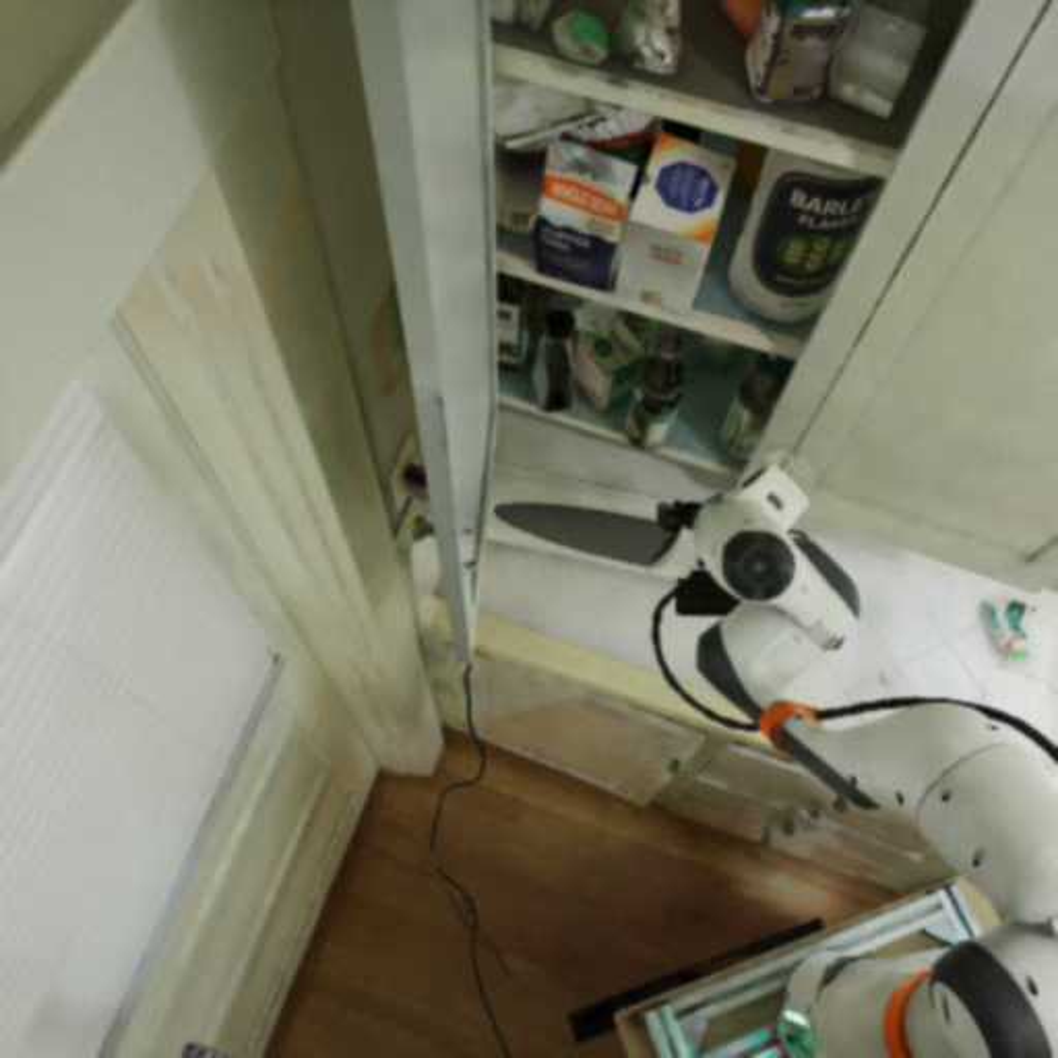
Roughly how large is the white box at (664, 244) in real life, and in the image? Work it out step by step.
Real size ~ 18.3 cm
Endpoints: (646, 303), (697, 144)
Size in pixels = sqrt((697 - 646)**2 + (303 - 144)**2) = 167 px
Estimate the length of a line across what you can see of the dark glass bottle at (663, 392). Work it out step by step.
Real size ~ 6.5 cm
Endpoints: (634, 385), (681, 397)
Size in pixels = sqrt((681 - 634)**2 + (397 - 385)**2) = 49 px
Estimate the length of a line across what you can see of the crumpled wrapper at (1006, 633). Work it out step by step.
Real size ~ 11.2 cm
Endpoints: (1004, 599), (1009, 660)
Size in pixels = sqrt((1009 - 1004)**2 + (660 - 599)**2) = 61 px
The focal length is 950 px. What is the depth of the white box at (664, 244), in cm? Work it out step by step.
Depth = focal length * real size / size in pixels = 950 * 18.3 / 167 = 104.1 cm
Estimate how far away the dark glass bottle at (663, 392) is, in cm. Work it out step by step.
Depth = focal length * real size / size in pixels = 950 * 6.5 / 49 = 126.0 cm
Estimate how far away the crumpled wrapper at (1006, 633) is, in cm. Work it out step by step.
Depth = focal length * real size / size in pixels = 950 * 11.2 / 61 = 174.4 cm
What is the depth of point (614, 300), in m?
1.16
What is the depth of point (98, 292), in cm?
50.7
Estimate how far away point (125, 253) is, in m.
0.52
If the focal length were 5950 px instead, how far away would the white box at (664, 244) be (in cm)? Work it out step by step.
Depth = focal length * real size / size in pixels = 5950 * 18.3 / 167 = 652.0 cm
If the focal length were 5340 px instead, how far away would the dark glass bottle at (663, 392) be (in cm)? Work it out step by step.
Depth = focal length * real size / size in pixels = 5340 * 6.5 / 49 = 708.4 cm
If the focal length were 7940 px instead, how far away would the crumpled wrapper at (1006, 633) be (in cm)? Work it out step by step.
Depth = focal length * real size / size in pixels = 7940 * 11.2 / 61 = 1457.8 cm
